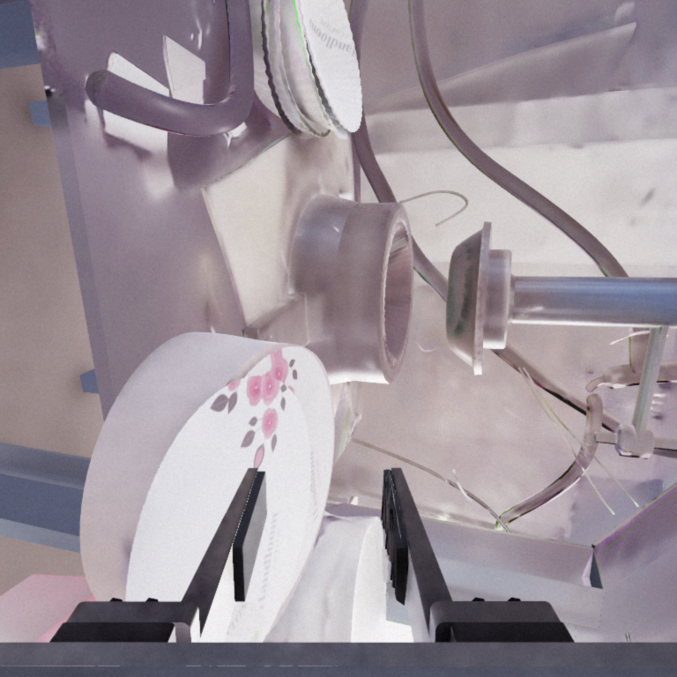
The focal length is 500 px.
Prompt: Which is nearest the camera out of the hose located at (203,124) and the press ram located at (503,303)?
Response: The hose

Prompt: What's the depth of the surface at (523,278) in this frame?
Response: 50.9 cm

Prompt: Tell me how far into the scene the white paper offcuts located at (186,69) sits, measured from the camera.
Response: 36.0 cm

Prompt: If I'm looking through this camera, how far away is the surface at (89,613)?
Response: 10.6 cm

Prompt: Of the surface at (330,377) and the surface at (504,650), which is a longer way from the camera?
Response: The surface at (330,377)

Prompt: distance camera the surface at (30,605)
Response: 73.6 cm

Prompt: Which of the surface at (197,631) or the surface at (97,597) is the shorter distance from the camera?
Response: The surface at (197,631)

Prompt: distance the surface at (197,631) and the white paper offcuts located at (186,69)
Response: 36.8 cm

